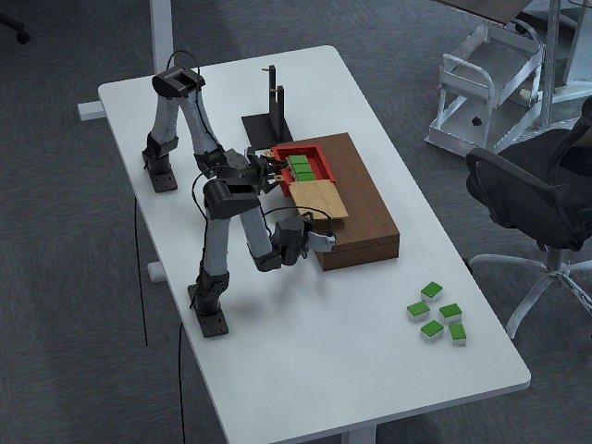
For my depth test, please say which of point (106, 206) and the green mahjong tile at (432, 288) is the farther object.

point (106, 206)

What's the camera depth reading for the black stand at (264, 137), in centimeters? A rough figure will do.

458

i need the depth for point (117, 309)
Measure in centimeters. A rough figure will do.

509

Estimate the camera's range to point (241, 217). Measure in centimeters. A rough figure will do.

381

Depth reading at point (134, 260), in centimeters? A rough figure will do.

528

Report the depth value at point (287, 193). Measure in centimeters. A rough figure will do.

420

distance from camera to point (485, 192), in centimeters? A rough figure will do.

472

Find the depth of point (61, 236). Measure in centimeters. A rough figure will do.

537

